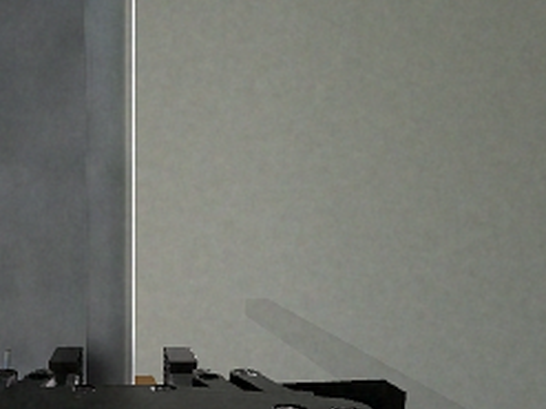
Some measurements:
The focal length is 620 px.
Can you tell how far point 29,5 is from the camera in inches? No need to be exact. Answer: Close to 9in.
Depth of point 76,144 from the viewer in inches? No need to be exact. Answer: Maybe 8in.
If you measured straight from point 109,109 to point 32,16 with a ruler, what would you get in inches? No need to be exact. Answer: That's roughly 4in.
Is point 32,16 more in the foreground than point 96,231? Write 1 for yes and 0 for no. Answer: 0
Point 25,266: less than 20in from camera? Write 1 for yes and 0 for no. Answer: 1
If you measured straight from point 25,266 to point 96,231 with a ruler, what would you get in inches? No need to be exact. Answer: They're about 3in apart.
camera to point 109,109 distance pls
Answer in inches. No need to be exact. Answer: 6in or so.
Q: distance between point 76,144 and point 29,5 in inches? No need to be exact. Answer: I get 2in.
